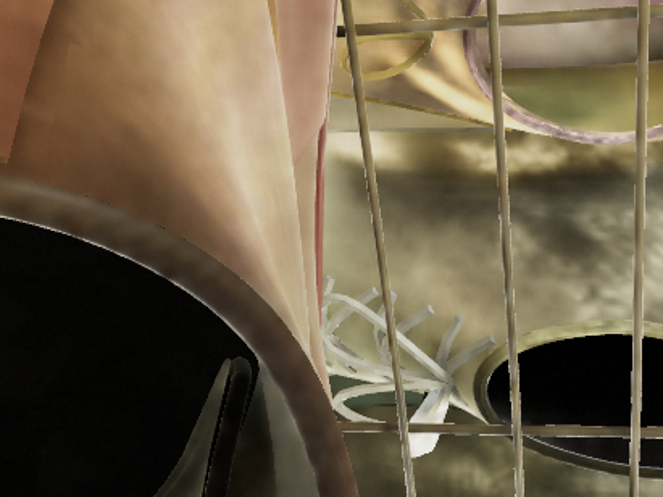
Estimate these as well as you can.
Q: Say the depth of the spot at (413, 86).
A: About 0.444 m.
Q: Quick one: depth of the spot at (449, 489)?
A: Maybe 0.560 m.
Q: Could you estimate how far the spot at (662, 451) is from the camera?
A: The depth is 0.464 m.
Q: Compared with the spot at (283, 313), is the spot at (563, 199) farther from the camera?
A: yes
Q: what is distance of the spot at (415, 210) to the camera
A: 0.463 m.
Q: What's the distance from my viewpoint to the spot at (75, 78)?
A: Depth: 0.093 m.
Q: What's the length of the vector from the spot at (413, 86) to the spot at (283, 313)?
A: About 0.355 m apart.
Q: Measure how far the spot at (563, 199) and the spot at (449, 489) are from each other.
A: ~0.159 m
